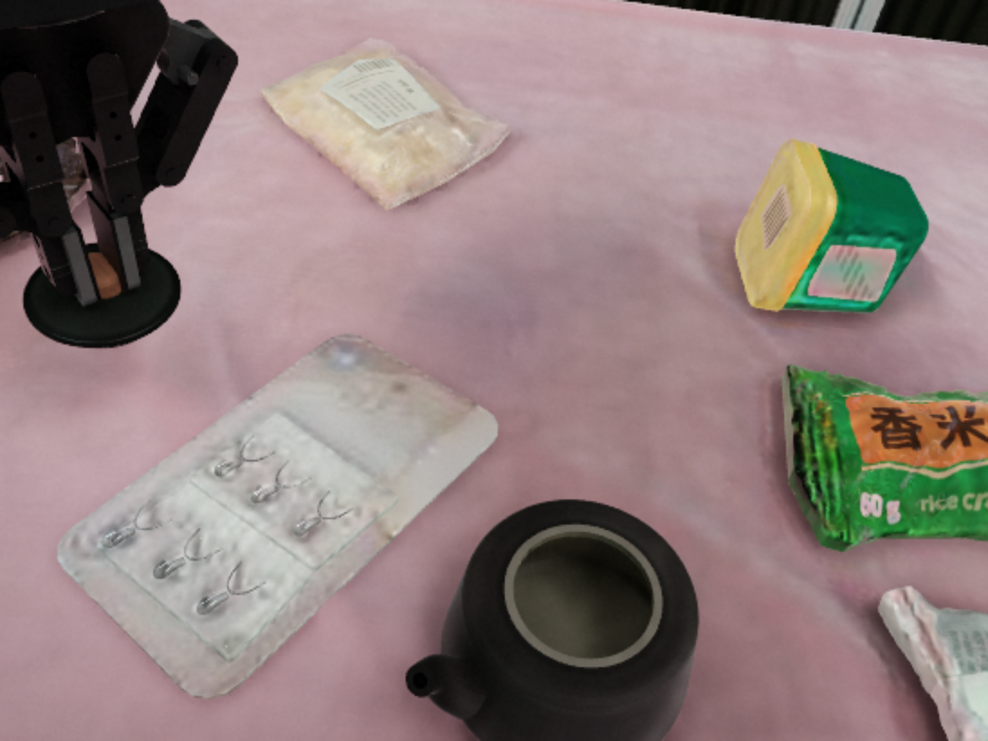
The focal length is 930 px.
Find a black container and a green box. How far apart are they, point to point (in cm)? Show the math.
Black container: at (570, 619), depth ≈ 38.7 cm
Green box: at (884, 211), depth ≈ 50.5 cm
Offset across the image ≈ 25.4 cm
Depth offset = 50.5 - 38.7 = 11.8 cm
Distance = √(offset across the image² + depth offset²) = √(25.4² + 11.8²) = 28.0 cm
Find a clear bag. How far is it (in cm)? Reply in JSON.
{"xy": [393, 118], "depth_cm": 58.7}
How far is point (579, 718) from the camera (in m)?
0.311
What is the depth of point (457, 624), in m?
0.338
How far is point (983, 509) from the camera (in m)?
0.440
